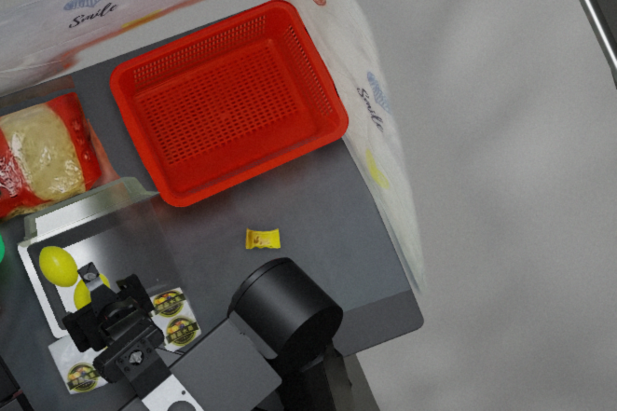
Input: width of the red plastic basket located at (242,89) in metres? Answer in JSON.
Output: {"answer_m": 0.34}
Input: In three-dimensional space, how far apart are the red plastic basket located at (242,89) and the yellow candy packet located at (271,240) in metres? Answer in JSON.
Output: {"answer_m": 0.26}
